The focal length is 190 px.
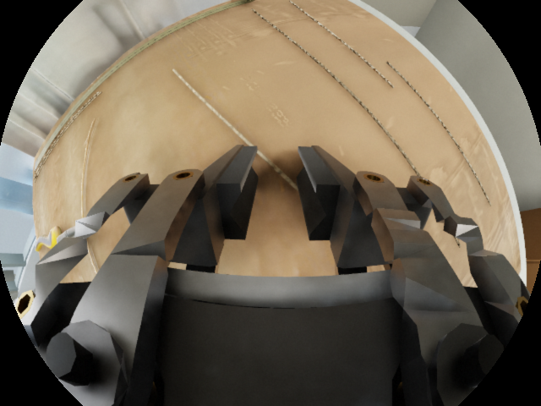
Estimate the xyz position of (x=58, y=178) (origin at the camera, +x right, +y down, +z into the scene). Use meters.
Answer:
(-0.252, -0.029, 0.123)

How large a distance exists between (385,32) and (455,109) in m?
0.131

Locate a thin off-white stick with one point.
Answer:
[211, 107]

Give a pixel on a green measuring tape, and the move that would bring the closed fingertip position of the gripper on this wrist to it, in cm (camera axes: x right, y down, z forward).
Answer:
(225,8), offset (-6.4, -23.6, 4.5)

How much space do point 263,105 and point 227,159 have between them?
0.234 ft

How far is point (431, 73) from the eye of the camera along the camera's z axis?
13.2 centimetres

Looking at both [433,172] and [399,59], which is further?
[399,59]

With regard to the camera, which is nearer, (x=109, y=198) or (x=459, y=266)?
(x=109, y=198)

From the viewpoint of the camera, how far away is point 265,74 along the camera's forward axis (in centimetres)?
12.8

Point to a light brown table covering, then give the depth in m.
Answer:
(295, 110), 0.122 m

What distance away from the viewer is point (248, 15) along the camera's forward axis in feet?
0.483

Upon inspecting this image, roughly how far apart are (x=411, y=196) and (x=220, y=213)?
6.1 cm

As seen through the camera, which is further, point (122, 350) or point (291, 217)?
point (291, 217)

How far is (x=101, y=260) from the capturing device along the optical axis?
10.8 centimetres

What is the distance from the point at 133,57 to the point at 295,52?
199 millimetres

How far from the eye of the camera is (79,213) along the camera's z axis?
115 mm

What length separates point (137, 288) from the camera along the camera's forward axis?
0.053 feet

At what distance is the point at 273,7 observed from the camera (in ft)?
0.494

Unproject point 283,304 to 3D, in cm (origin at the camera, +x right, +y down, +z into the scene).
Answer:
(0.2, 1.3, 2.2)

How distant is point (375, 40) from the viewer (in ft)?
0.454
